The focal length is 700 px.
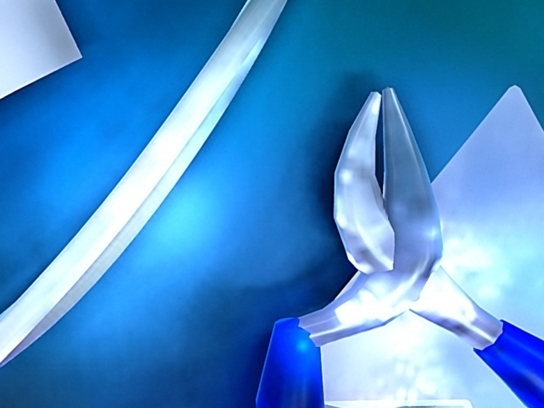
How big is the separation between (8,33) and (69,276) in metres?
0.04

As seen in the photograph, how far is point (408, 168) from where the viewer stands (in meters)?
0.11

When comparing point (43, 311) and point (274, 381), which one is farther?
point (274, 381)

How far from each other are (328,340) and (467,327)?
2.2cm

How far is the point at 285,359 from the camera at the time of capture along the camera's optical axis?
0.367ft

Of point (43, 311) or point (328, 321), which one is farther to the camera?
point (328, 321)

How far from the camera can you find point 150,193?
99 millimetres

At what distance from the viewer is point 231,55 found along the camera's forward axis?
0.09 metres

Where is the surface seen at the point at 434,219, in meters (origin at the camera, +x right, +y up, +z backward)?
(0.025, -0.002, -0.109)

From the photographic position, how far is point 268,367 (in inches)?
4.50

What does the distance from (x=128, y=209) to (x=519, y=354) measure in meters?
0.07

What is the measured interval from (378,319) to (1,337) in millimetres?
56

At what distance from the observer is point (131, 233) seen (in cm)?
10.1

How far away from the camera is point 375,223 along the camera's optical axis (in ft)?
0.35

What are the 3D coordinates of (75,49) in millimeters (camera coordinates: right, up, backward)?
(-29, 23, -104)

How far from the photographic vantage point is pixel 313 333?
112mm
